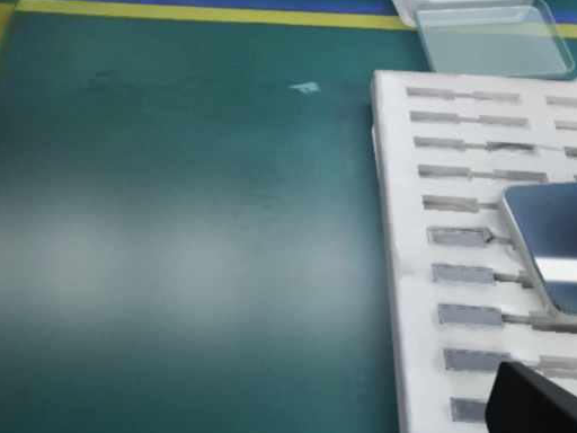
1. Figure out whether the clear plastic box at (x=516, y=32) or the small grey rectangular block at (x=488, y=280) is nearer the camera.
small grey rectangular block
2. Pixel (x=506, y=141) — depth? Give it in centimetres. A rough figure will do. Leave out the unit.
32
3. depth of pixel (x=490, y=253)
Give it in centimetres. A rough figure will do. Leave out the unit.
27
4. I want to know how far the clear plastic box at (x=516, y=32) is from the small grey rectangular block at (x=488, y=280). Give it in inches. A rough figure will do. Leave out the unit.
8
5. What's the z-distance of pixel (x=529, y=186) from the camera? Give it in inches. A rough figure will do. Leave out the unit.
11
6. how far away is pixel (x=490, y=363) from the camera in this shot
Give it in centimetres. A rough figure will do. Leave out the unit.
24
